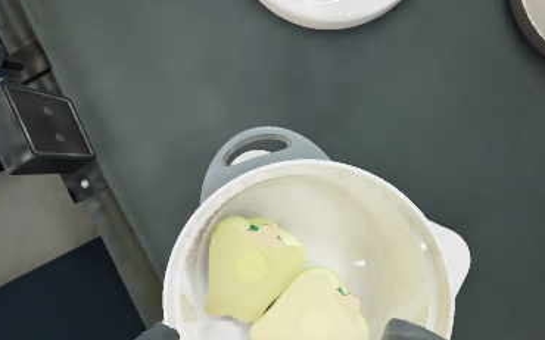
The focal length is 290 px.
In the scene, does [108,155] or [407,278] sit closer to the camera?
[407,278]

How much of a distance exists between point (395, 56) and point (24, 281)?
17.74 inches

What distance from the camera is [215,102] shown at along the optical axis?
21.5cm

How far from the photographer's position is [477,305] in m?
0.211

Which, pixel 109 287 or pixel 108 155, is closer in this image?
pixel 108 155

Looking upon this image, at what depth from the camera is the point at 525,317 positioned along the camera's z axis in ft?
0.695

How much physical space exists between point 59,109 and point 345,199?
0.192 metres

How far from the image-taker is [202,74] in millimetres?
217

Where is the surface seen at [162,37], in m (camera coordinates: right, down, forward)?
(-0.081, -0.091, 0.218)

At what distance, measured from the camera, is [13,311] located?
30.5 centimetres

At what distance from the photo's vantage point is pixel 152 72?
215mm

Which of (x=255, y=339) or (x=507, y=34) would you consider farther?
(x=507, y=34)

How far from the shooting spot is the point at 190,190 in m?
0.207

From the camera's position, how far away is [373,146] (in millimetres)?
218

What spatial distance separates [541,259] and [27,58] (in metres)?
0.390

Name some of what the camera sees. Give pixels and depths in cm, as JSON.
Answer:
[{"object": "pepper", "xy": [259, 250], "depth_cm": 14.2}]

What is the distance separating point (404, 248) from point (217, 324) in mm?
108

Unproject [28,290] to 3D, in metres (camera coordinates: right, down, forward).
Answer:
(-0.299, 0.148, 0.309)
